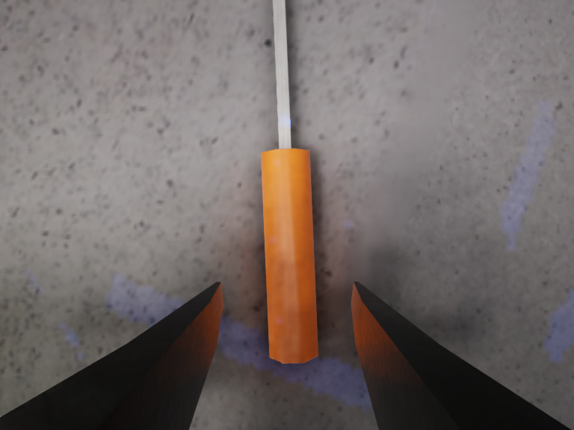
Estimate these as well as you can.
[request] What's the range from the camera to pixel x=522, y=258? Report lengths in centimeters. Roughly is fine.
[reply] 14 cm
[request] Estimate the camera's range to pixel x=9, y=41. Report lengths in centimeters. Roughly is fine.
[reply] 15 cm
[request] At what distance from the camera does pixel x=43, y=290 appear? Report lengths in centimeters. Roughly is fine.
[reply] 14 cm
